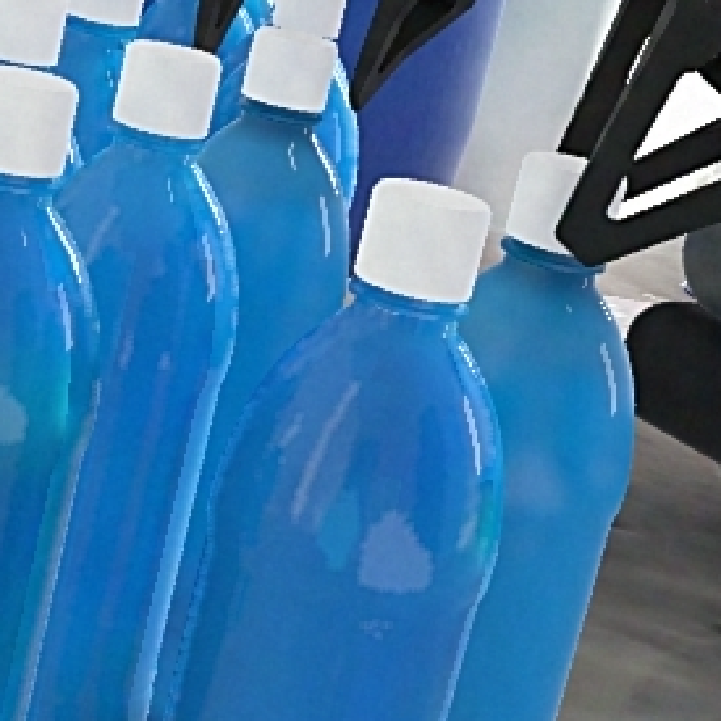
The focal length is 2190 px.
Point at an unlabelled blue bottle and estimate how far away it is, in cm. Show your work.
Location: (363, 525)
Edges: (197, 569), (469, 629)
Size in the image = √((469 - 197)² + (629 - 569)²) = 279 px
Actual size ≈ 7.2 cm
Depth = focal length · actual size / size in the image = 2190 · 7.2 / 279 = 56.5 cm
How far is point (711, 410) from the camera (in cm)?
114.2
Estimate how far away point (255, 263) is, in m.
0.780
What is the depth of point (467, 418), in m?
0.556
